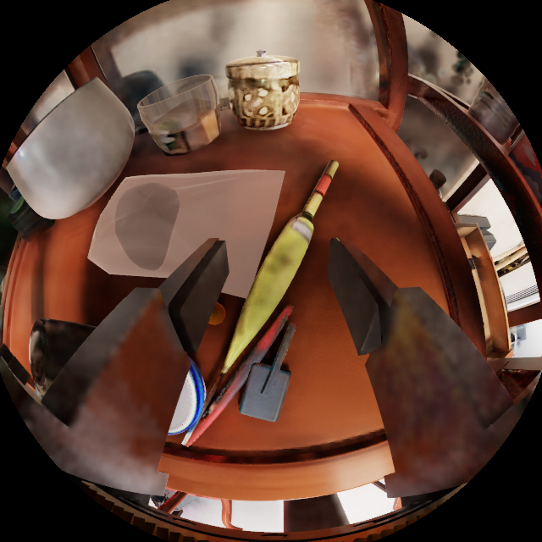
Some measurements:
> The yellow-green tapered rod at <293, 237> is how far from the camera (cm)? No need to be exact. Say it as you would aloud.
Nine centimetres.
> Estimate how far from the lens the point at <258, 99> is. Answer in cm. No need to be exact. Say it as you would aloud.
Eleven centimetres.
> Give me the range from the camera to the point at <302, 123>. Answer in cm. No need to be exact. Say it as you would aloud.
Fifteen centimetres.
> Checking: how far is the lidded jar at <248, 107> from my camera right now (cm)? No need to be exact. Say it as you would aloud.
Twelve centimetres.
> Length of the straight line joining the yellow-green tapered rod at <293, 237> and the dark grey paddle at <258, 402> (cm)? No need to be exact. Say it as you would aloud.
Eight centimetres.
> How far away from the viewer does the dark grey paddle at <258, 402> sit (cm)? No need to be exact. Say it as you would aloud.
Seven centimetres.
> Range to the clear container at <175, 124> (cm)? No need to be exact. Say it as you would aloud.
Ten centimetres.
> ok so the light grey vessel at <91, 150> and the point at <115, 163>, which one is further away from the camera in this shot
The point at <115, 163>.
